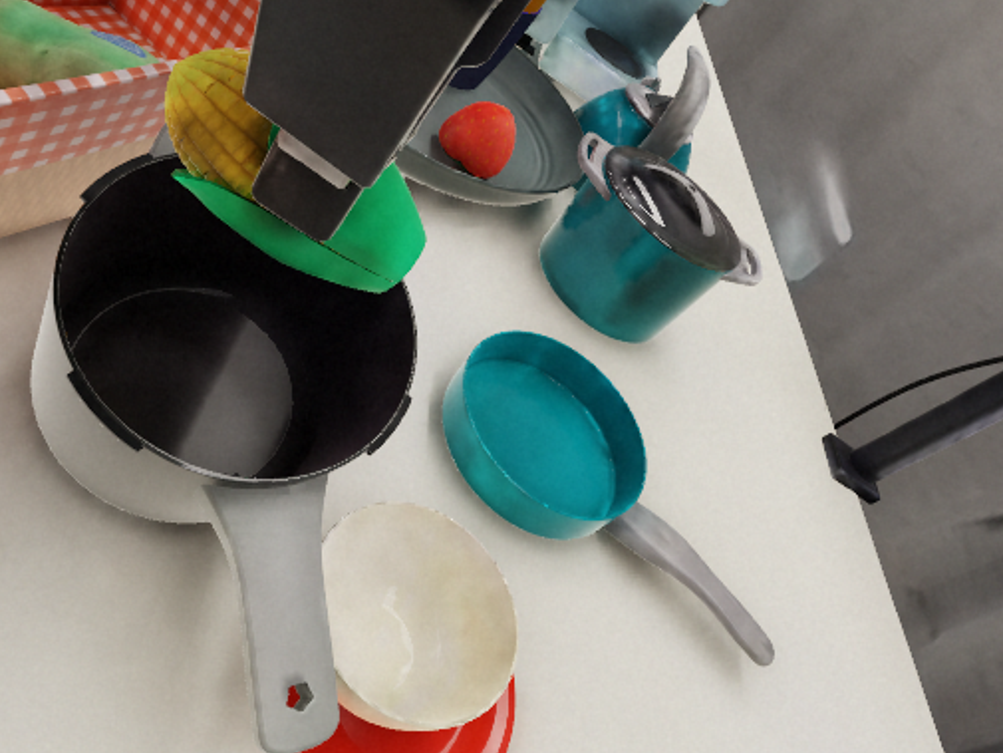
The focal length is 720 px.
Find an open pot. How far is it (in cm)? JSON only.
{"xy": [130, 352], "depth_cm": 27.8}
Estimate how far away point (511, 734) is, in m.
0.274
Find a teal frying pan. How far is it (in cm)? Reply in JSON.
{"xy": [543, 440], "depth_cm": 39.0}
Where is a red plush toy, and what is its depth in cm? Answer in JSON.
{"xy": [485, 124], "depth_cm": 48.6}
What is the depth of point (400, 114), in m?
0.108
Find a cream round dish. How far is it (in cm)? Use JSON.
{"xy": [455, 616], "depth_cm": 27.9}
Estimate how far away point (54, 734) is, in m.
0.208
